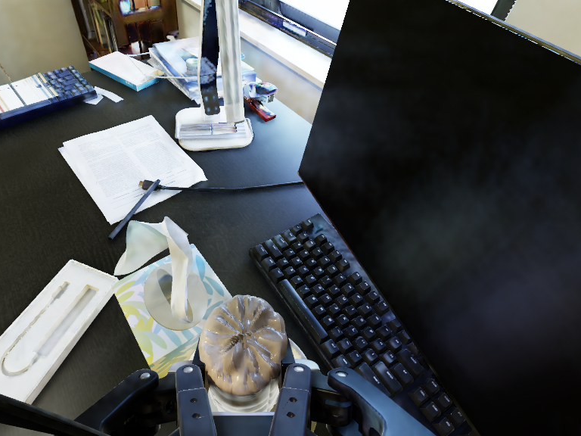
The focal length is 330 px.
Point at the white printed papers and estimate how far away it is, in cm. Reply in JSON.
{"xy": [101, 163], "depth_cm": 72.7}
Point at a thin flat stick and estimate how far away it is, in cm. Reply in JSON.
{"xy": [121, 223], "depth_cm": 60.8}
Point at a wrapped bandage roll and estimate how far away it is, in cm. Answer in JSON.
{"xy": [228, 336], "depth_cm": 17.4}
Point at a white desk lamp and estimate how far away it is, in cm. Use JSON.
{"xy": [224, 26], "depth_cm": 61.5}
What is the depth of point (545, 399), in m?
0.28
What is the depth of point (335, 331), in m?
0.47
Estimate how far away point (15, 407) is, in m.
0.09
